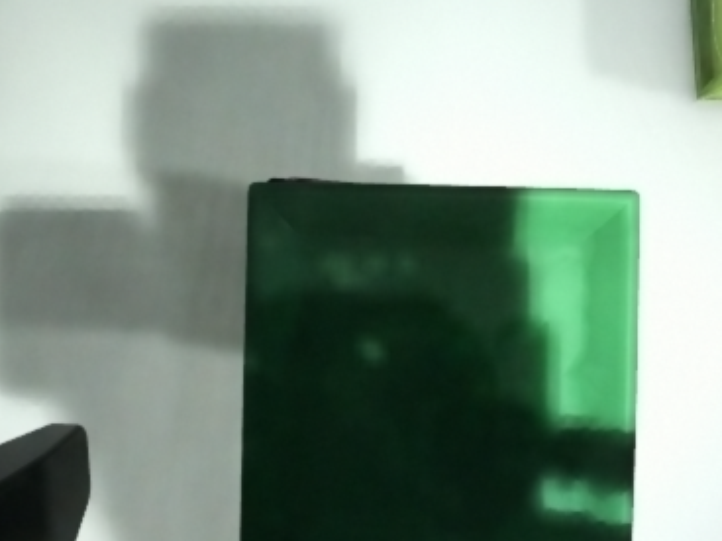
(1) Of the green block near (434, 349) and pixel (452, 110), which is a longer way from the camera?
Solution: My answer is pixel (452, 110).
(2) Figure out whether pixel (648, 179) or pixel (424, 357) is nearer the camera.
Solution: Pixel (424, 357) is closer to the camera.
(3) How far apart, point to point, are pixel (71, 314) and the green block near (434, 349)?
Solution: Just about 24.4 cm.
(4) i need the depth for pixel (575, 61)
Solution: Its depth is about 33.4 cm.
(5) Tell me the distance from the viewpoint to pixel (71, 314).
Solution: 32.9 cm from the camera.
